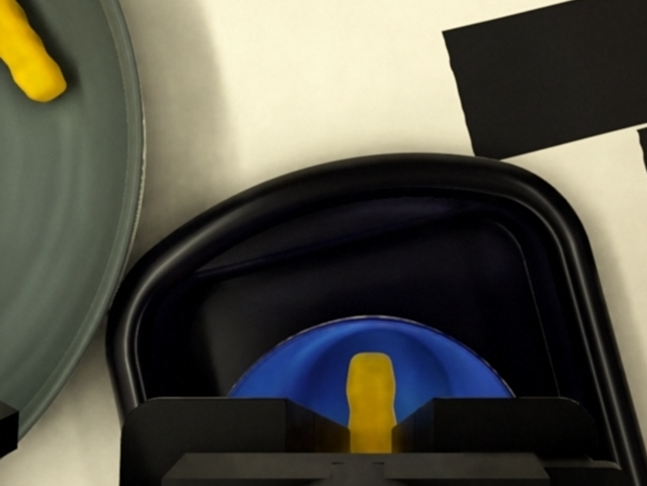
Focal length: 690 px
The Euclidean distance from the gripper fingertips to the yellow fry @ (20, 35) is 0.175 meters.
